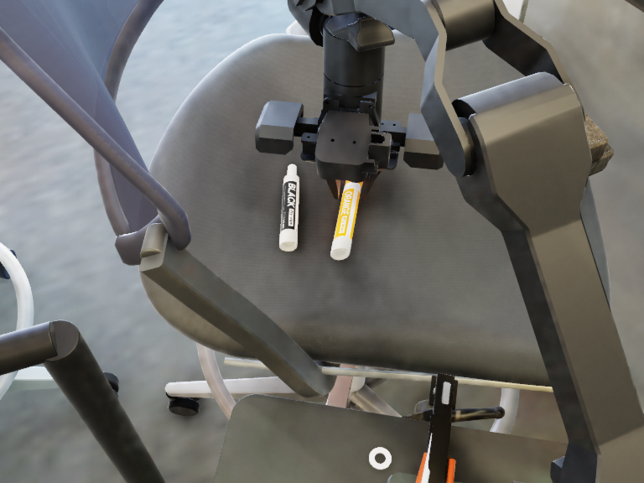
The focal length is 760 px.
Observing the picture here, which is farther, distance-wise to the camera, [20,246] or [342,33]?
[20,246]

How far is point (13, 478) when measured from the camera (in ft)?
4.651

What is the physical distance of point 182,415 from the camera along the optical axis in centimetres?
147.4

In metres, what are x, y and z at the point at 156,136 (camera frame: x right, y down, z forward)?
(-0.417, -0.265, 1.904)

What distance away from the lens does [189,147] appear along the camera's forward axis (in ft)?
3.000

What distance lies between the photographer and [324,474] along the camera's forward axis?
0.669m

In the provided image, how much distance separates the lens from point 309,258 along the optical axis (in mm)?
793

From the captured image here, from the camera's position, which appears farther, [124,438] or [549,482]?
[549,482]

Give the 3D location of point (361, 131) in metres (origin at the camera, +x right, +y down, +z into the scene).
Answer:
(0.036, -0.101, 0.692)

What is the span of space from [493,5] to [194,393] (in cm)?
107.7

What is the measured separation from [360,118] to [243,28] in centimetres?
153.6

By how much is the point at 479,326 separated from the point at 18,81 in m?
1.692

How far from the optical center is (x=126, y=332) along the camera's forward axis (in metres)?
1.588

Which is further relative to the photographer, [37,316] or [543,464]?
[37,316]

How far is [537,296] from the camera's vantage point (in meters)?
0.467

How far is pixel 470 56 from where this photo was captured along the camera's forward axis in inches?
37.25

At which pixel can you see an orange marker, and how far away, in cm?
(350, 194), 82.0 cm

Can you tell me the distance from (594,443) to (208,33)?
6.125ft
